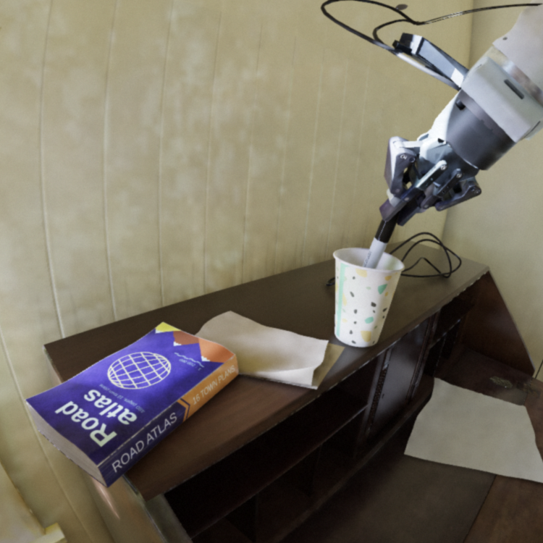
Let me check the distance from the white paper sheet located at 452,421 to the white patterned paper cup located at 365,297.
46.0cm.

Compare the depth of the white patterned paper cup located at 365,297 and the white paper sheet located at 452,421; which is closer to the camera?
The white patterned paper cup.

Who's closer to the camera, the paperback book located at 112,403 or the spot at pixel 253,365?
The paperback book located at 112,403.

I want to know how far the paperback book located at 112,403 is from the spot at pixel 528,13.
48.5cm.

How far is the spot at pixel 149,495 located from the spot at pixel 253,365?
19.2cm.

